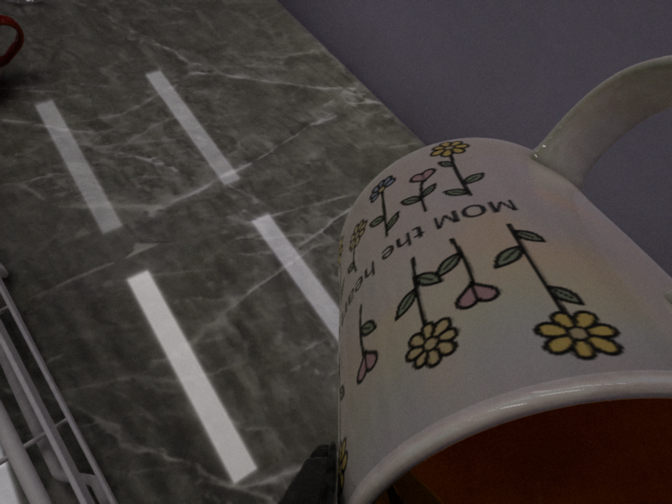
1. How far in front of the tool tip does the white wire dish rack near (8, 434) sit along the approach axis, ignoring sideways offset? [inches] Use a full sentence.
The along-axis distance from the fingertips to the white wire dish rack near (8, 434) works out to 1.3 inches.
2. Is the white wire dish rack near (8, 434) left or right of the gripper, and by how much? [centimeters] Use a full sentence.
The sideways correction needed to align the end effector with the white wire dish rack near (8, 434) is 11.8 centimeters to the left.
